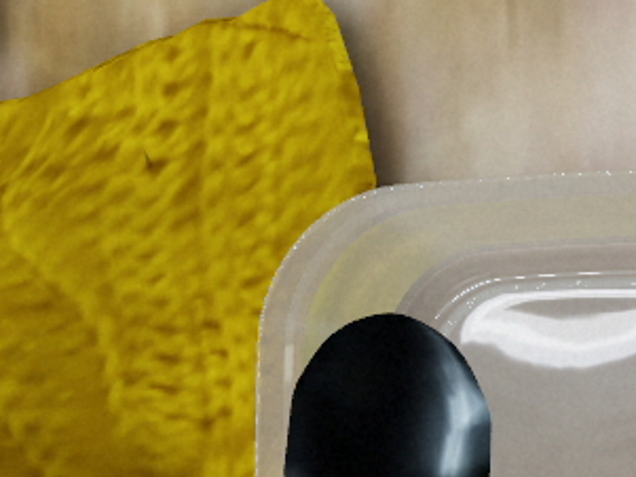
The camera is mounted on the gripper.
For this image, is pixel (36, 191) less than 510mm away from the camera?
Yes
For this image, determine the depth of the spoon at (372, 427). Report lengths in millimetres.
~221mm
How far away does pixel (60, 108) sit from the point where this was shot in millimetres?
~347mm
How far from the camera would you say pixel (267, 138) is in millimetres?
~326mm
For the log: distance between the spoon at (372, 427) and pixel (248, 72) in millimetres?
~135mm
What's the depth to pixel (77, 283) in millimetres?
~320mm
